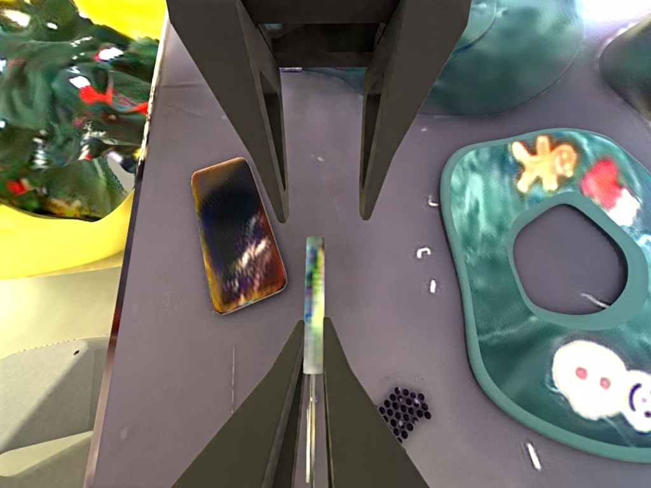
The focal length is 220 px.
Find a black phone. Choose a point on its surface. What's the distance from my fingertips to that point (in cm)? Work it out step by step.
Where the fingertips would meet: pixel (314, 328), depth ≈ 10.5 cm
Black phone: pixel (243, 277), depth ≈ 21.6 cm
Ahead = object depth − fingertip depth = 21.6 − 10.5 = 11.1 cm
Right of the fingertips ≈ -7.4 cm
Down from the fingertips ≈ -0.7 cm
Straight-line distance = √(ahead² + right² + down²) = √(11.1² + (-7.4)² + (-0.7)²) = 13.4 cm
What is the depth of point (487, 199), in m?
0.237
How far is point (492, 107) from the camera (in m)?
0.285
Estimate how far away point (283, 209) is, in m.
0.105
